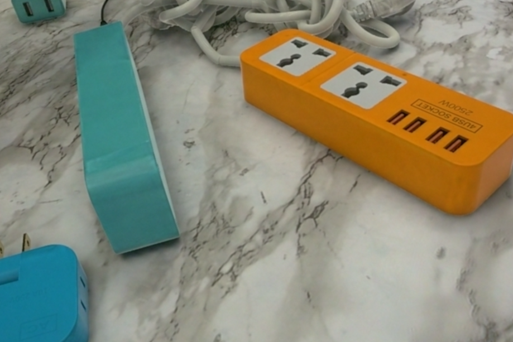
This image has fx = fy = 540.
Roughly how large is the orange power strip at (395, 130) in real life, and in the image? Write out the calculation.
Actual span ≈ 15.7 cm
Endpoints: (241, 70), (510, 175)
Span in pixels = √((510 - 241)² + (175 - 70)²) = 289 px
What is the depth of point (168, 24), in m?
0.424
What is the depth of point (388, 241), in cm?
24.4
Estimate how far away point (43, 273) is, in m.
0.231
